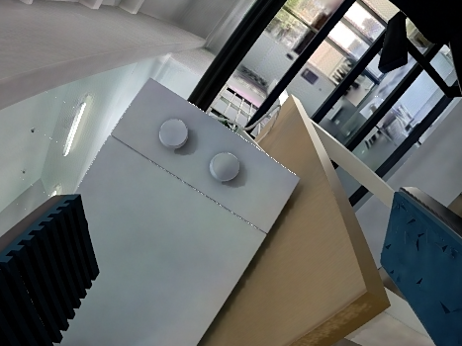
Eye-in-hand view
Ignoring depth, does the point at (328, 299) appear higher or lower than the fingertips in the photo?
Lower
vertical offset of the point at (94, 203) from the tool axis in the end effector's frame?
Down 10.2 centimetres
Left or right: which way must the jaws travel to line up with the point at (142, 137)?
Left
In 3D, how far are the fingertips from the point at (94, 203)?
33.7 centimetres
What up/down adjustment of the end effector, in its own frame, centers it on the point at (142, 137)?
Down 2.9 centimetres
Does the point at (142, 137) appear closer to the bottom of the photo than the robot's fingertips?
No
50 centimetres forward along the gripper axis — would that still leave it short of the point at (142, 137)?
No
